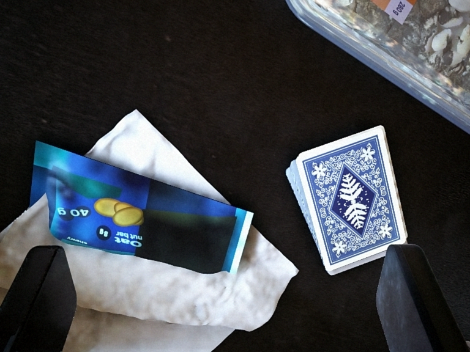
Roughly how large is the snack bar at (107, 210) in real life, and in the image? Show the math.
Actual size ≈ 14.3 cm
Opposite edges: (31, 185), (240, 255)
Size in the image = √((240 - 31)² + (255 - 185)²) = 220 px
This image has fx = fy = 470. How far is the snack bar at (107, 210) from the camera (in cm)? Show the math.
Distance = focal length × actual size / size in the image = 470 × 14.3 / 220 = 30.6 cm
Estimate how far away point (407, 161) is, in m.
0.346
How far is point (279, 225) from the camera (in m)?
0.340
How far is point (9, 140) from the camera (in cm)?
29.3
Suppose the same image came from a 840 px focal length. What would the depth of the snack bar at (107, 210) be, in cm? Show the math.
Distance = focal length × actual size / size in the image = 840 × 14.3 / 220 = 54.6 cm
